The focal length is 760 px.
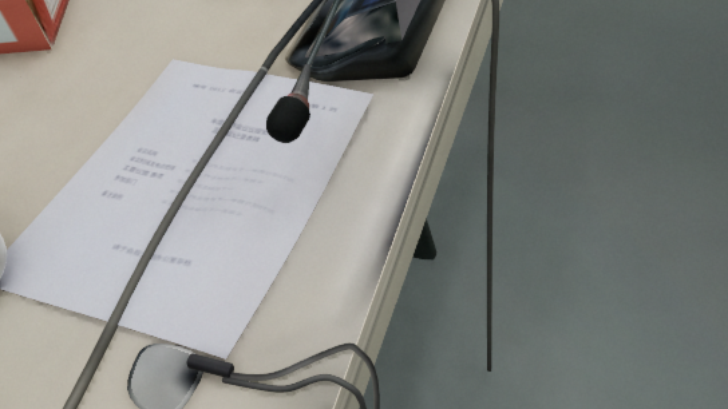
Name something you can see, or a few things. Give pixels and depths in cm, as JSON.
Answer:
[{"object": "white paper sheet", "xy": [212, 276], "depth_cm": 56.6}, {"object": "grey rounded disc", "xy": [165, 394], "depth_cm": 50.5}]

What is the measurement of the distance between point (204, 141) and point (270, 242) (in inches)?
5.73

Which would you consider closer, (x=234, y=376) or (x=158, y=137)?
(x=234, y=376)

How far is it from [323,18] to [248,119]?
16.5cm

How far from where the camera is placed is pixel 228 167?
0.656 meters

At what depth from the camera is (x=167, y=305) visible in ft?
1.814

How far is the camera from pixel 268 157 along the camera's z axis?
0.657m

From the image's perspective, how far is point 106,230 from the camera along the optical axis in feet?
2.014

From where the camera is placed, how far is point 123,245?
600 mm

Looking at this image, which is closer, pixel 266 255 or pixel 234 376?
pixel 234 376

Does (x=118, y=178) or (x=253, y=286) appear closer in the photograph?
(x=253, y=286)

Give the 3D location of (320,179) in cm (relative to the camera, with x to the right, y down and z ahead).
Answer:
(-3.7, -2.1, 64.0)

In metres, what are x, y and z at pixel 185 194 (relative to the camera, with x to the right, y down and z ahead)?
(-0.149, -0.008, 0.633)

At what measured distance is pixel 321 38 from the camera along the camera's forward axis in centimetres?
63.0

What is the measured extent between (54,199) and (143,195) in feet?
0.255

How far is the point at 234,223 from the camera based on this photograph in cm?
59.8

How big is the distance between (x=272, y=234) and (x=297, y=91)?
0.371 feet

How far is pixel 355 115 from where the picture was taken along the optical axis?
0.691 m
